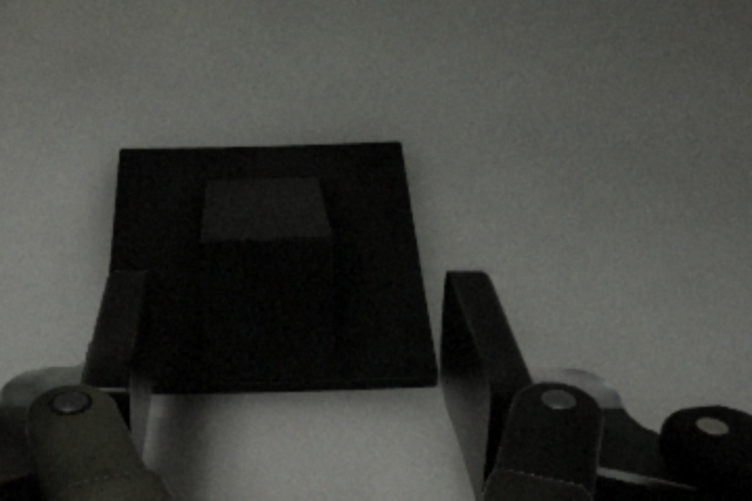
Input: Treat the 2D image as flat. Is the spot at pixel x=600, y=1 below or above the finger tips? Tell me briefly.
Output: The spot at pixel x=600, y=1 appears above the finger tips in the 2D image.
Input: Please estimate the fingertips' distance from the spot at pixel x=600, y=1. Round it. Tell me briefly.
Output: The distance from the fingertips to the spot at pixel x=600, y=1 is 17 centimeters.
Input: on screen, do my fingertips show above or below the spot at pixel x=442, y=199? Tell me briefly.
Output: The fingertips appear below the spot at pixel x=442, y=199 in the frame.
